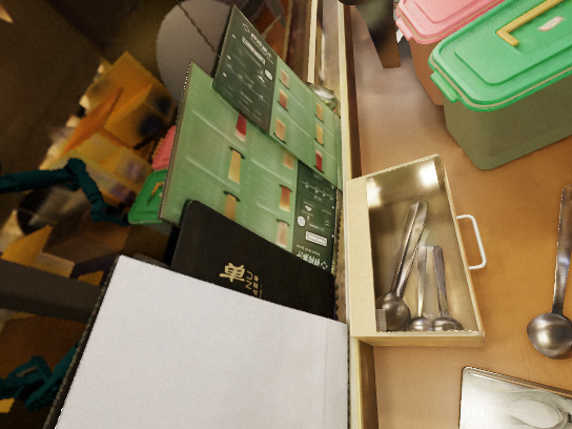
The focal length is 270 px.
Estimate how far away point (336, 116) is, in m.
0.85
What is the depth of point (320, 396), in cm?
44.6
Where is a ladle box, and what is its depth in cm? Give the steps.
Pixel: (399, 239)
Opposite edges: (414, 159), (419, 345)
Size in pixels = sqrt((419 - 414)^2 + (345 - 159)^2) = 186 px
Actual size: about 37.7 cm
Depth = focal length * actual size / size in pixels = 270 * 37.7 / 186 = 54.7 cm
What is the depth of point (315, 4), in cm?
119.9
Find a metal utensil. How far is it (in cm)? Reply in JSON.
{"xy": [548, 326], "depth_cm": 44.6}
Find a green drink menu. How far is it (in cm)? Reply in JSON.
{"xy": [242, 58], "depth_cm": 58.0}
